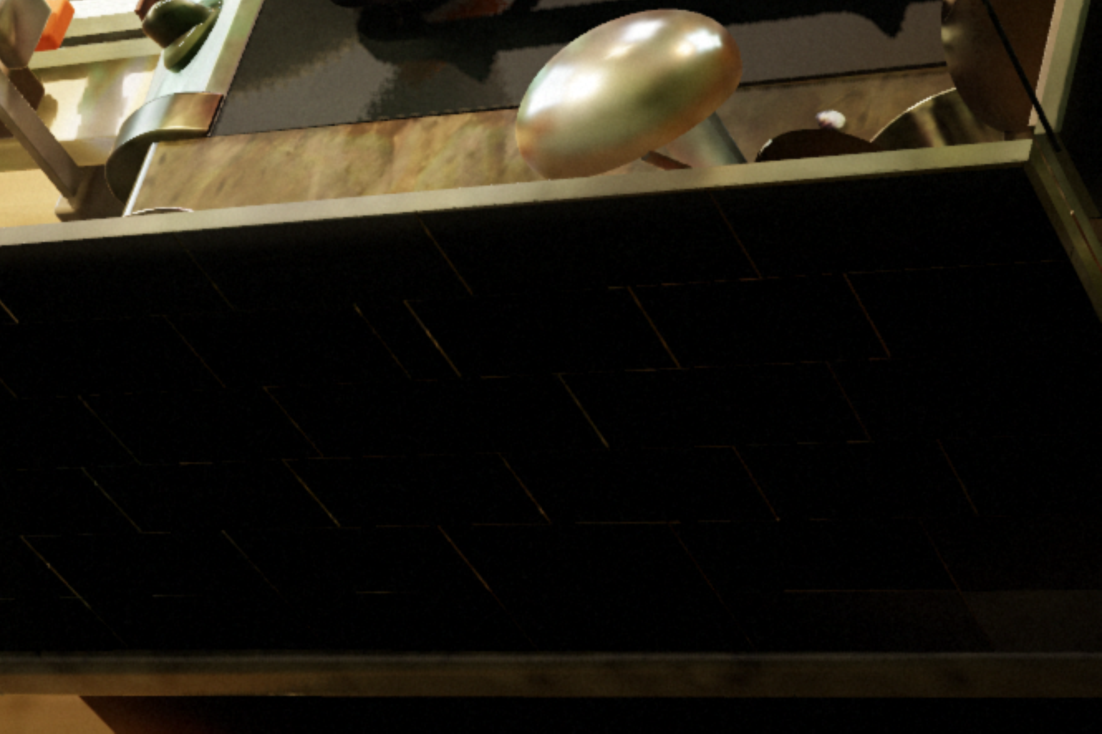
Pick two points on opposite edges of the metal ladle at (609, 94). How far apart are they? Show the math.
Physical span ≈ 7.8 cm
Edge pixels: (522, 102), (738, 83)
Apparent span = sqrt((738 - 522)^2 + (102 - 83)^2) = 217 px
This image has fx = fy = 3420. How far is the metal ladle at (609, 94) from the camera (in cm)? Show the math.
Distance = focal length * physical span / apparent span = 3420 * 7.8 / 217 = 122.9 cm
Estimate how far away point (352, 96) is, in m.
1.72
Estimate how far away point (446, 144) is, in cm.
166.6
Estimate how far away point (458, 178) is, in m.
1.65
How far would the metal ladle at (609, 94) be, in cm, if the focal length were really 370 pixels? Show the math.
Distance = focal length * physical span / apparent span = 370 * 7.8 / 217 = 13.3 cm
